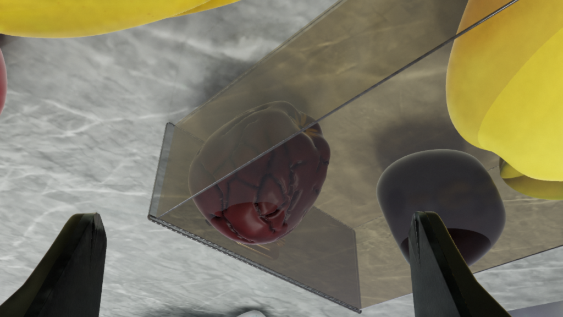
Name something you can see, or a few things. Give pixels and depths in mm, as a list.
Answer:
- dark red brown fruit [265,217]: 236 mm

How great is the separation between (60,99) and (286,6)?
13.1 cm

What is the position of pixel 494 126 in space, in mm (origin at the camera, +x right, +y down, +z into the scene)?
(75, -11, 183)

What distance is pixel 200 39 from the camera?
0.774 ft

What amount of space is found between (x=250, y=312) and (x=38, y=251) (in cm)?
19.5

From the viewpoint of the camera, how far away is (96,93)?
26.5 cm

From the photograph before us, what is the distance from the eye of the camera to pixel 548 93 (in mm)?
162

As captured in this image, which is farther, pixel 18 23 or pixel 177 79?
pixel 177 79

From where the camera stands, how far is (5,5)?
0.136 metres

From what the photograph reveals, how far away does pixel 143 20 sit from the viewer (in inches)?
5.49

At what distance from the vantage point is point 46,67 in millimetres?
251

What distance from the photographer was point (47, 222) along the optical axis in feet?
1.214

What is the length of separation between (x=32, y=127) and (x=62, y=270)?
0.644 feet

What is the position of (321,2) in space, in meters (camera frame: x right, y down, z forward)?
(0.017, -0.066, 0.219)

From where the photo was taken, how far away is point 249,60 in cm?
24.5

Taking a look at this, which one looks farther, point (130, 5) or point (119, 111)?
point (119, 111)

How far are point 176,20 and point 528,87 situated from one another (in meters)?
0.145
